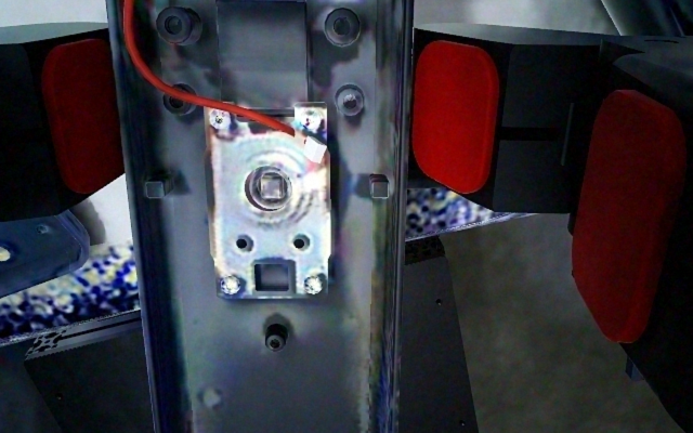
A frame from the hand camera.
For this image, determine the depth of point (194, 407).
7.2 in.
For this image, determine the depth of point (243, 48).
5.8 in.
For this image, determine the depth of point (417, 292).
26.3 in.
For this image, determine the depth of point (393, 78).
5.9 in.
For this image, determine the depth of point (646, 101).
2.9 in.
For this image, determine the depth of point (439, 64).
5.3 in.
